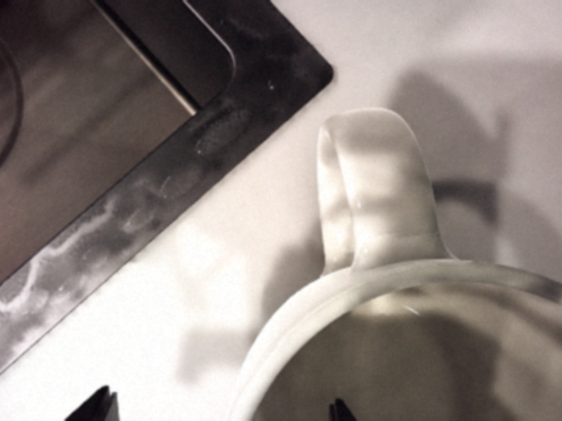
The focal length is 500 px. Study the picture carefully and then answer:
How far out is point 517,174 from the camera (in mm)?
182

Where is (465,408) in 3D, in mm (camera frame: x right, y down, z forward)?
(61, 66, 167)

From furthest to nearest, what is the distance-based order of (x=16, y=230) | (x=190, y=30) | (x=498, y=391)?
(x=16, y=230) > (x=190, y=30) > (x=498, y=391)

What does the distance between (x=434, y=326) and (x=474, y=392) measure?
2.4cm

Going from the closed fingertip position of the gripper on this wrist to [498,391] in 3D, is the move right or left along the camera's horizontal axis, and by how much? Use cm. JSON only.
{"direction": "right", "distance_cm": 7.9}

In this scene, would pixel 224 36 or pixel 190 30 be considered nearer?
pixel 224 36

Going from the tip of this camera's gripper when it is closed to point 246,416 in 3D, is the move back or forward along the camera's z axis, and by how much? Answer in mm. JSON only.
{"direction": "back", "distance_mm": 21}

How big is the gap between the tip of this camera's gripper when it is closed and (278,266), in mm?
78

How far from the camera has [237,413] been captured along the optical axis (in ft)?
0.274

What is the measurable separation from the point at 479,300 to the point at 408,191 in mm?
50

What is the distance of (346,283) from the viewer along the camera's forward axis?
92 mm

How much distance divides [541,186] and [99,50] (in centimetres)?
34.8

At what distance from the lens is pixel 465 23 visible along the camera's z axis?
18.7 centimetres

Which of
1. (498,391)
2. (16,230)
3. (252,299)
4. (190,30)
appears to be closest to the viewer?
(498,391)

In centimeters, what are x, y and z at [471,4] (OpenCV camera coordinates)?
(7.1, -7.7, 18.8)

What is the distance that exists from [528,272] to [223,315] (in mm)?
112

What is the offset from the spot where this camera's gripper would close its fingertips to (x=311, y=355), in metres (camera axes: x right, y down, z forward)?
(0.022, 0.006, 0.065)

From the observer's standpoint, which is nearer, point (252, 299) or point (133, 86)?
point (252, 299)

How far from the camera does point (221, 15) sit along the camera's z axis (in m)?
0.183

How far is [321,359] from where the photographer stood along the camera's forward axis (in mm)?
169

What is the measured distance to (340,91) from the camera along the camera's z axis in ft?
0.604

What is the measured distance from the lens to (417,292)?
166mm

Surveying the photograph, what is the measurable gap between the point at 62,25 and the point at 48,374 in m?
0.326

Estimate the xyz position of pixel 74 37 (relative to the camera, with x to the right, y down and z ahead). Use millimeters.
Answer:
(-169, -141, 403)

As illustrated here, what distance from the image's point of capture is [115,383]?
0.566 ft

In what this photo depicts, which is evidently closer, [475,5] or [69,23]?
[475,5]

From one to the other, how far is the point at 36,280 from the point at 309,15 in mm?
138
